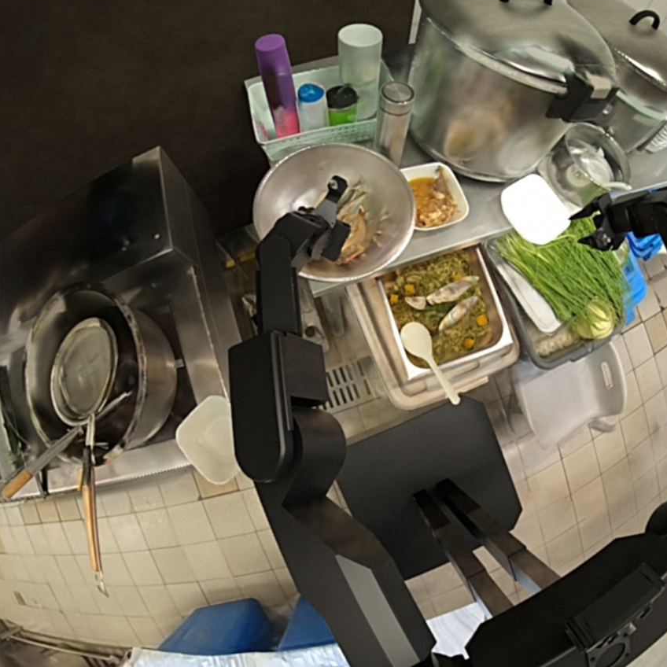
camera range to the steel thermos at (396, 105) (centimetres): 51.5
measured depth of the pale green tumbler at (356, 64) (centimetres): 58.3
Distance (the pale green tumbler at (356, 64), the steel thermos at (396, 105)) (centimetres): 18.3
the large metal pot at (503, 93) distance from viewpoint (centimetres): 44.2
